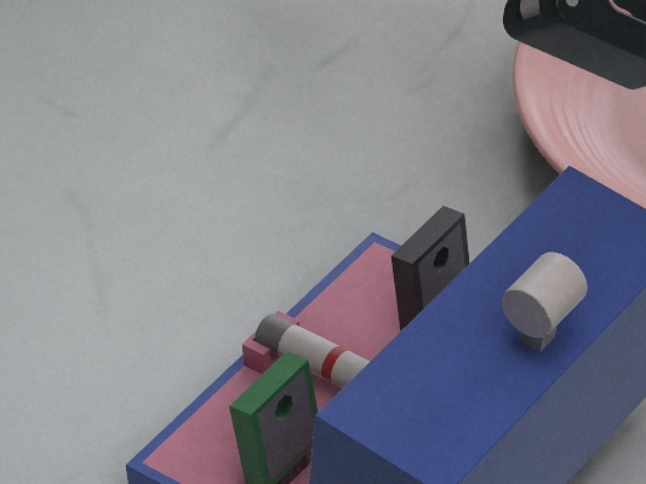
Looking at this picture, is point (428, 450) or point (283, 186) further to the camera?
point (283, 186)

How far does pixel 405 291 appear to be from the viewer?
100.1cm

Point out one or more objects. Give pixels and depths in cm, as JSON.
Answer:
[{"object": "green block", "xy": [272, 445], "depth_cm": 95.8}]

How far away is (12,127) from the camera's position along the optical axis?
3.766ft

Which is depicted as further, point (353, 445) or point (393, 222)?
point (393, 222)

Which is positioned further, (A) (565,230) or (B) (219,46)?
(B) (219,46)

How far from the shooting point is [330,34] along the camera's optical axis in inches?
46.44

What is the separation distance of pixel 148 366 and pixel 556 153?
166 millimetres

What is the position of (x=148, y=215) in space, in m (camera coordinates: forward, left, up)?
(1.107, 0.064, 0.010)

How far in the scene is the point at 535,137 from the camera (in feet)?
3.576

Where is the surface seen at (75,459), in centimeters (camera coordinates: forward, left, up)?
(101.8, 8.3, -7.3)

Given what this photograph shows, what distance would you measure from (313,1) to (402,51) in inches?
1.90

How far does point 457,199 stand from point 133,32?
0.532 ft

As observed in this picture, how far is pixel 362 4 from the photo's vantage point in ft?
3.912

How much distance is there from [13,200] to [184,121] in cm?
7.4

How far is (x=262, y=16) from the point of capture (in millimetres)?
1190

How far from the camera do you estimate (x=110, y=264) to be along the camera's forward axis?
108.9cm

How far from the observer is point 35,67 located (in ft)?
3.852
